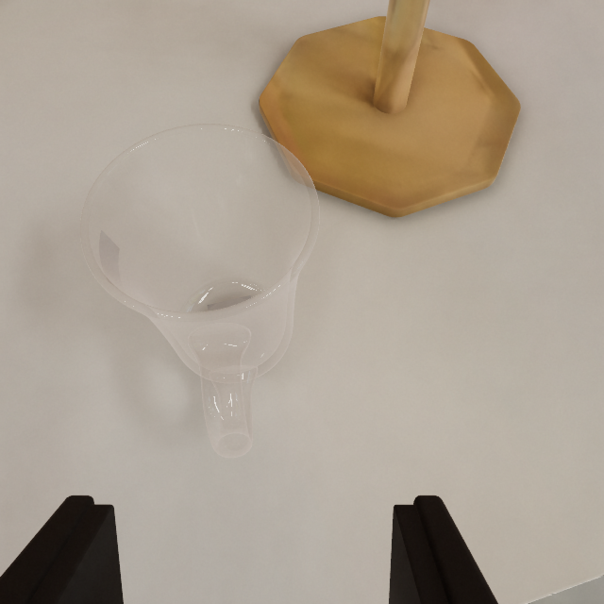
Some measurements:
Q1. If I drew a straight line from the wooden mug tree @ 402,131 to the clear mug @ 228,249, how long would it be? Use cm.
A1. 14.4 cm

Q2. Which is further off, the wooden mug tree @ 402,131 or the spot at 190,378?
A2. The wooden mug tree @ 402,131

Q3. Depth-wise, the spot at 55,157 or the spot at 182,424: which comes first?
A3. The spot at 182,424

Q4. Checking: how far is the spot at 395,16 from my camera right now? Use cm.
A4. 27.2 cm

